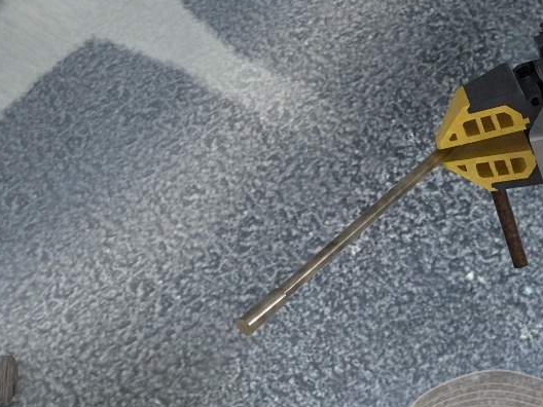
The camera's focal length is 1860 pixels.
### what's the real distance the long metal rod at 300,276 to the steel engine valve at 8,363
(in centimeters)
29

### What distance is the spot at 346,244 from the camera at in centimeters?
115

### Tell which is farther away: the long metal rod at 300,276 or the steel engine valve at 8,363.
steel engine valve

### Depth reading at the spot at 471,131 in centimeters?
120

### Between the spot at 479,83 and the spot at 530,93, what's the distance in centimeters?
4

### Find the distance between the spot at 489,80 and the camera. (in centimeters)
121

### distance camera the spot at 503,153
(in centimeters)
120

